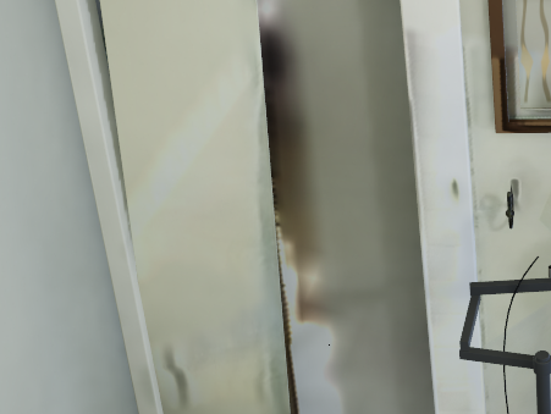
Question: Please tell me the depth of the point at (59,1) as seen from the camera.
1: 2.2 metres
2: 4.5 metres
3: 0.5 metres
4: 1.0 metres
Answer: 2

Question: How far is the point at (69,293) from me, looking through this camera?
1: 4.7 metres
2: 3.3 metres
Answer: 1

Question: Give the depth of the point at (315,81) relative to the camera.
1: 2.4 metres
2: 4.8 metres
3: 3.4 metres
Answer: 2

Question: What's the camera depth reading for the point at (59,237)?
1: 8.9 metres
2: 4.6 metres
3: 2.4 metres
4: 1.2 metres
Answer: 2

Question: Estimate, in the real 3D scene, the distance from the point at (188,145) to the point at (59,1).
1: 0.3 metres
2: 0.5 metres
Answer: 2

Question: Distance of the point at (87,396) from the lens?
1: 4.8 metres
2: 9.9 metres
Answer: 1

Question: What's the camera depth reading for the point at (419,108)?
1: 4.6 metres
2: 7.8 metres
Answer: 1

